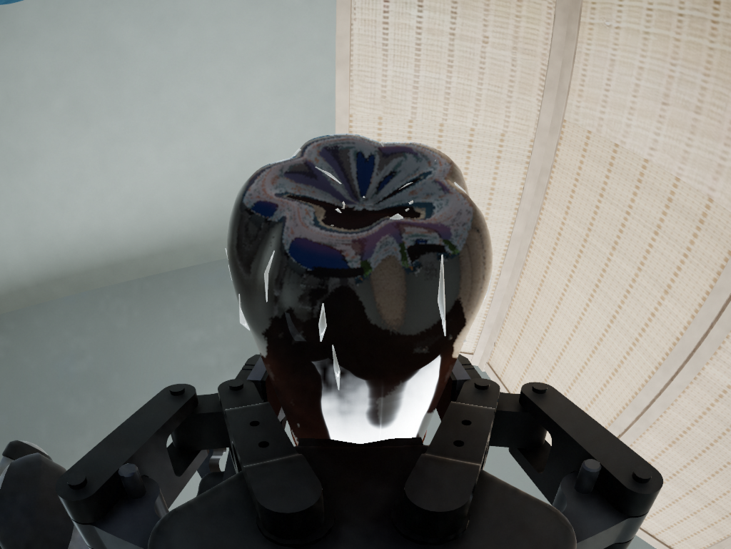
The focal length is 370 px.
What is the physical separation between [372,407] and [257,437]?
0.028m

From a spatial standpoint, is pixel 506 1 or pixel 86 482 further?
pixel 506 1

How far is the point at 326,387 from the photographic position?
0.252 feet

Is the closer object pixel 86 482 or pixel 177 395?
pixel 86 482

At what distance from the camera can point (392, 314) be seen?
0.063m

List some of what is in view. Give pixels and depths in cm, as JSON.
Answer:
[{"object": "soda bottle", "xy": [341, 332], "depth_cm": 6.2}]

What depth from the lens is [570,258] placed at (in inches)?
26.37

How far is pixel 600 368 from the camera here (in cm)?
62.4

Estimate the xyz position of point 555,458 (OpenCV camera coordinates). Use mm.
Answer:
(52, 50, 82)

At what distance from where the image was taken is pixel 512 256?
83.0 cm

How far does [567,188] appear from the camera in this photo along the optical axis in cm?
63.8

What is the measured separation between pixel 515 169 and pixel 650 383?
50.8 centimetres

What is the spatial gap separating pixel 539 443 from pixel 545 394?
1.7 centimetres

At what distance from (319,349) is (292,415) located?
0.176ft

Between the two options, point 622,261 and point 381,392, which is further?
point 622,261

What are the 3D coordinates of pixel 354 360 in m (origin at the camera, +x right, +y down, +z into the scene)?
(-0.002, 0.016, 0.066)

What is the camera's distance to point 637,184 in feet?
1.579

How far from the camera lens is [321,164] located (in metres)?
0.082
